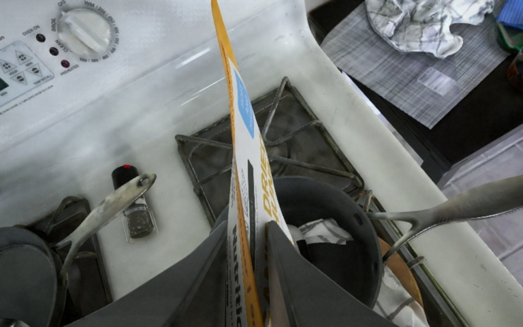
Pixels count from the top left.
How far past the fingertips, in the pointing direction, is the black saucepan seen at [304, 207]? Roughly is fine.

18 centimetres.

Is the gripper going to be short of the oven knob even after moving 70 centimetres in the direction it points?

No.

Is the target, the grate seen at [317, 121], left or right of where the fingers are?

Right.

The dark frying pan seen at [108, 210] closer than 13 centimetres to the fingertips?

No.

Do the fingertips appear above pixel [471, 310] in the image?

Yes.

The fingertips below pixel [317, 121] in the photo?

Yes.

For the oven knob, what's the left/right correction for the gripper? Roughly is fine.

19 centimetres to the left.

